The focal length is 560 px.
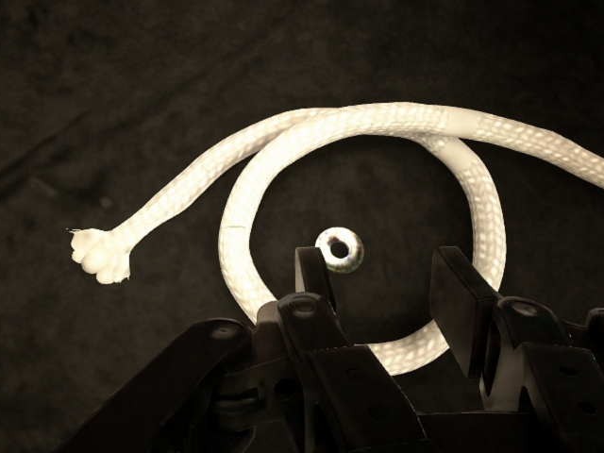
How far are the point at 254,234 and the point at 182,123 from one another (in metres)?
0.064

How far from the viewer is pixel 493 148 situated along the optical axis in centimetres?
28.6

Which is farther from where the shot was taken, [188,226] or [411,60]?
[411,60]

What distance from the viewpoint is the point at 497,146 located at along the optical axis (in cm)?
28.7

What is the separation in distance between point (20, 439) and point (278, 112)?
178 millimetres

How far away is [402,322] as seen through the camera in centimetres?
25.1

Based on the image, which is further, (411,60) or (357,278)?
(411,60)

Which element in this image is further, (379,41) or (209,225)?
(379,41)

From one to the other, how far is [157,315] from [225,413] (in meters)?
0.122

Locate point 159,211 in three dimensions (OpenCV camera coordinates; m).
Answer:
(-0.062, -0.006, 0.242)

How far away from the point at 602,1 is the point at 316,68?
175 mm

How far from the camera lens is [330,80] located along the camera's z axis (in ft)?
0.938

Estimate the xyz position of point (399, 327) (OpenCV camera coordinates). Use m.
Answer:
(0.043, 0.044, 0.250)

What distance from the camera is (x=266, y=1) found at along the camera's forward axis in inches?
11.60

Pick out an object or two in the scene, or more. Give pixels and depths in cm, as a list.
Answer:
- washer (329,238): 25.5 cm
- white rope (281,129): 26.1 cm

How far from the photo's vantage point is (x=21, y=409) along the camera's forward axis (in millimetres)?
212

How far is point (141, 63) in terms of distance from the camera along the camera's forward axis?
274mm

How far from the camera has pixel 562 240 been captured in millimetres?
274
